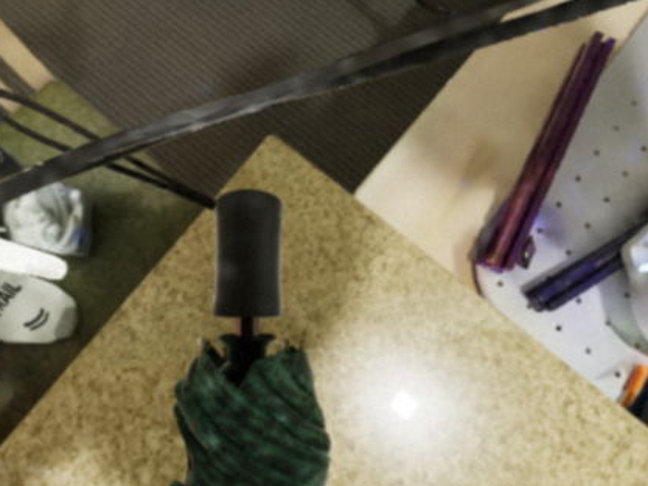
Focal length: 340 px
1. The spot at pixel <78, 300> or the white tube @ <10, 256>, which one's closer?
white tube @ <10, 256>
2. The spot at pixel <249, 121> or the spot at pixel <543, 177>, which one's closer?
spot at pixel <543, 177>
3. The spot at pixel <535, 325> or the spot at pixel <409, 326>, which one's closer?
spot at pixel <409, 326>
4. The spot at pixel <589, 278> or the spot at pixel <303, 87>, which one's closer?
spot at pixel <303, 87>
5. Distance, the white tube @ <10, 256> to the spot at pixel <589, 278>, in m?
0.622
